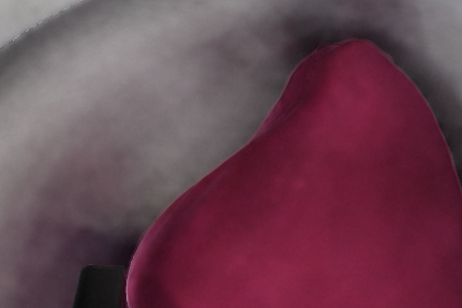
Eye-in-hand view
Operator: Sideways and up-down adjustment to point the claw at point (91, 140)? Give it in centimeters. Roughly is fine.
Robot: left by 4, up by 2
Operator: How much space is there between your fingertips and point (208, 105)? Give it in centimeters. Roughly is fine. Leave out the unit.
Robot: 4
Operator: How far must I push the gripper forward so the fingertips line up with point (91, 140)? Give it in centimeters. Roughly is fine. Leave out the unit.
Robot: 2
